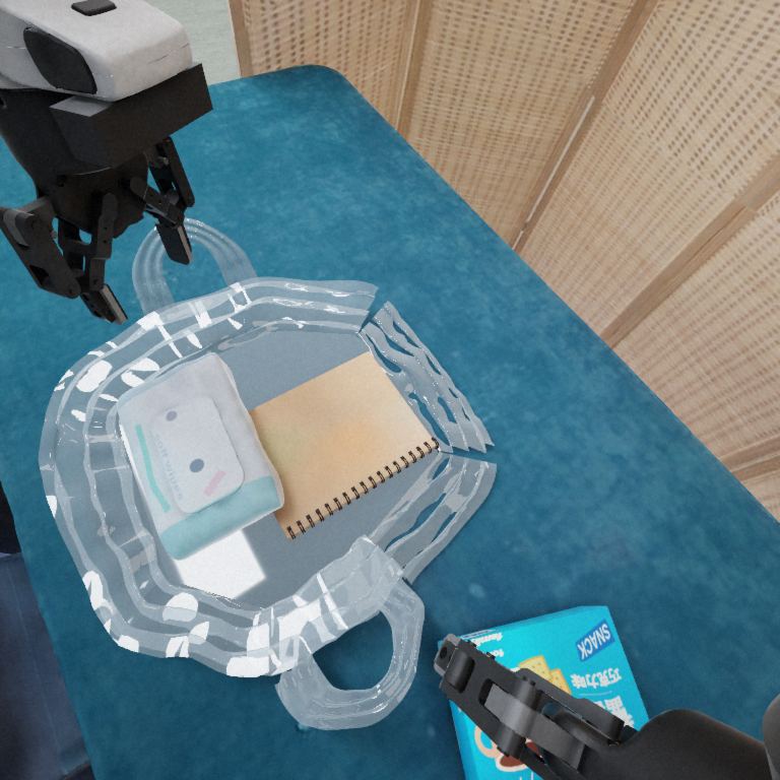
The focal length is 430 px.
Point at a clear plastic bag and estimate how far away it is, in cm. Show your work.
Position in the image: (243, 581)
Edge pixels: (55, 389), (444, 548)
Span in the image = sqrt((444 - 55)^2 + (548 - 389)^2) = 420 px
True span ≈ 43.0 cm
Distance from the camera = focal length * true span / span in the image = 430 * 43.0 / 420 = 44.0 cm
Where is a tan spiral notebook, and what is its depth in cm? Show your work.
Position in the image: (343, 449)
Edge pixels: (296, 386), (363, 492)
Span in the image = sqrt((363 - 296)^2 + (492 - 386)^2) = 125 px
True span ≈ 14.6 cm
Distance from the camera = focal length * true span / span in the image = 430 * 14.6 / 125 = 50.2 cm
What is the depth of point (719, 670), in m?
0.43
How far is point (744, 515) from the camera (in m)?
0.51
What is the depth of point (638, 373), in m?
1.26
